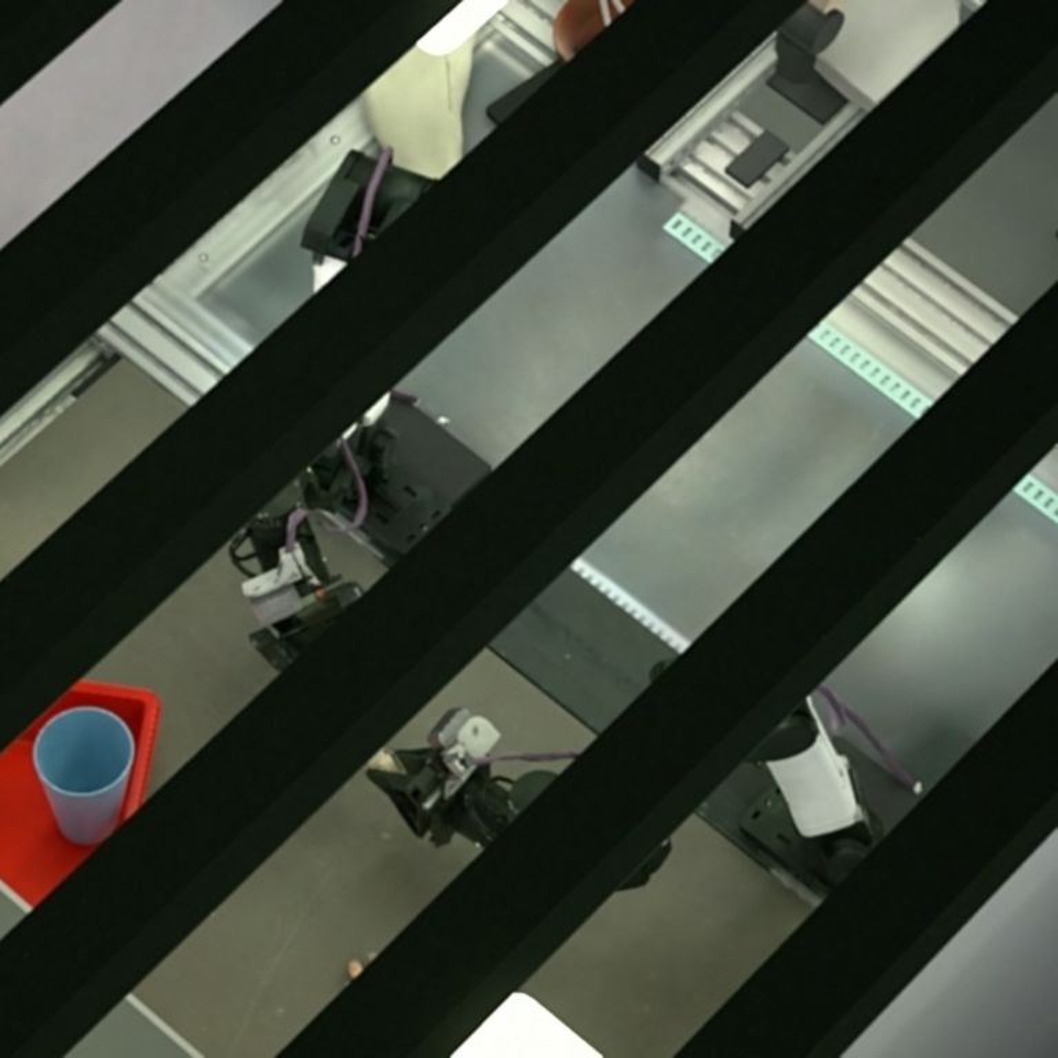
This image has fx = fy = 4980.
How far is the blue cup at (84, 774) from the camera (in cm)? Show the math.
True span ≈ 8.4 cm
Opposite edges: (34, 762), (125, 785)
Span in the image = sqrt((125 - 34)^2 + (785 - 762)^2) = 94 px
Depth = focal length * true span / span in the image = 4980 * 8.4 / 94 = 445.0 cm
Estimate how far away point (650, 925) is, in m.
4.538
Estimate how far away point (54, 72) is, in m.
4.483
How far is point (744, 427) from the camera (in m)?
4.798
